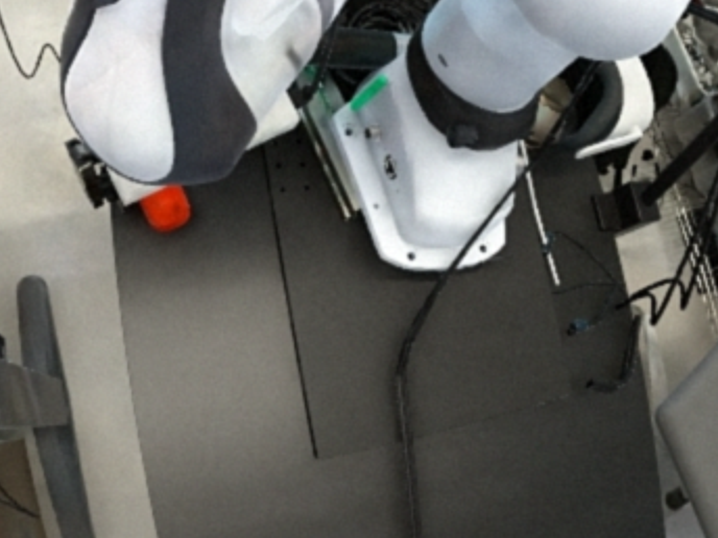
Between the surface at <97, 432> and the coiled black cable near <410, 17>, the distance is 974 mm.
The real-world distance between the surface at <264, 80> and the surface at <347, 124> is approximately 323 mm.
From the viewpoint of this photo, the coiled black cable near <410, 17> is 682 mm away.
The surface at <264, 80> has a depth from the camera of 264 mm.
Of the surface at <418, 428> and the surface at <55, 96>, the one nearer the lens is the surface at <418, 428>.
Comparing the surface at <347, 124> and the surface at <97, 432>, the smaller distance from the camera belongs to the surface at <347, 124>.
Seen from the camera, the surface at <474, 434> lies at a depth of 634 mm.
